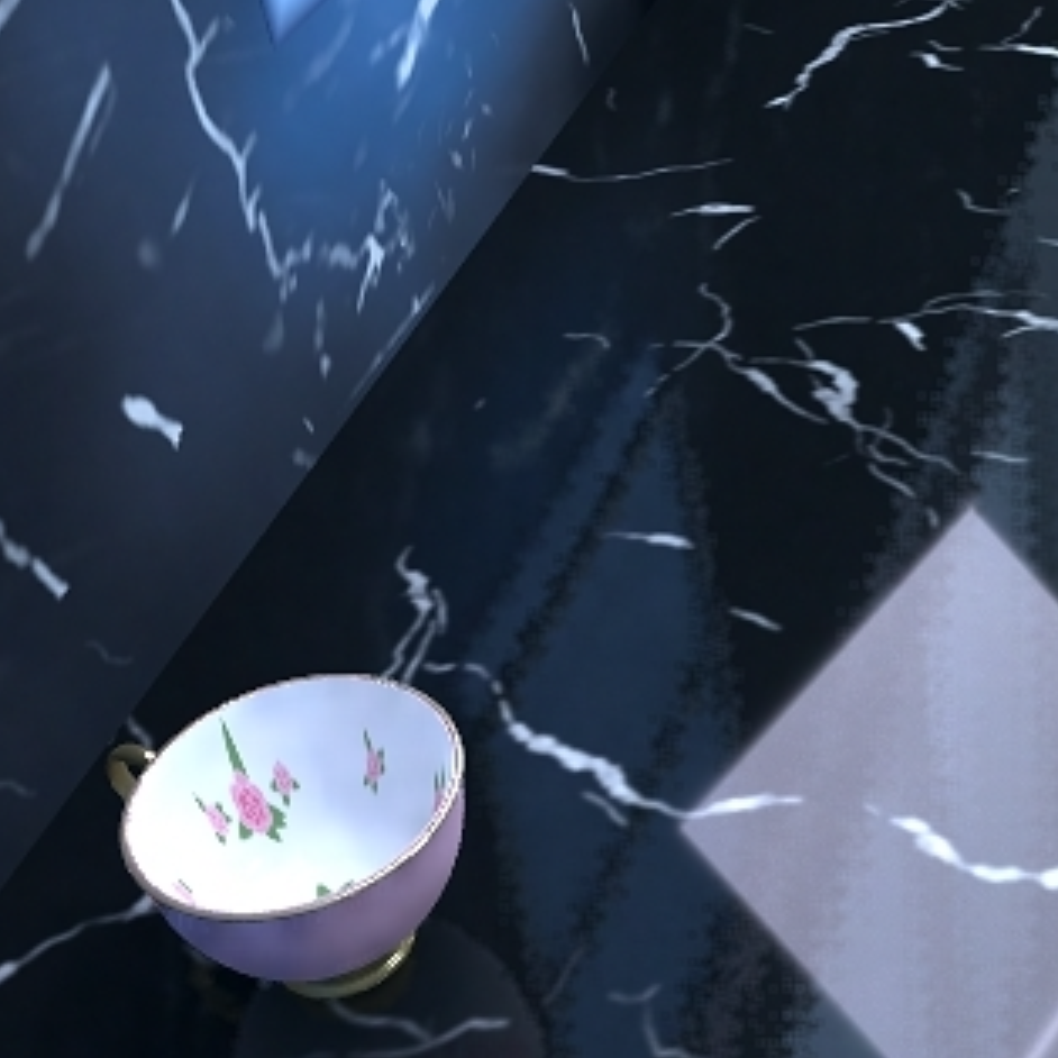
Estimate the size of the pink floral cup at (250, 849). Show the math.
Physical size ≈ 8.9 cm
Edges: (130, 872), (464, 810)
Apparent size = √((464 − 130)² + (872 − 810)²) = 340 px
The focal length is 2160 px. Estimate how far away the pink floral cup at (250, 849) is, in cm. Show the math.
Distance = focal length × physical size ÷ apparent size = 2160 × 8.9 ÷ 340 = 56.5 cm
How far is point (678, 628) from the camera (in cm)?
72.0
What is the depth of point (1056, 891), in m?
0.600
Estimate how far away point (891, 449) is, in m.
0.787
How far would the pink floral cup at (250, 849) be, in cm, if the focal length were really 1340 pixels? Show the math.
Distance = focal length × physical size ÷ apparent size = 1340 × 8.9 ÷ 340 = 35.1 cm
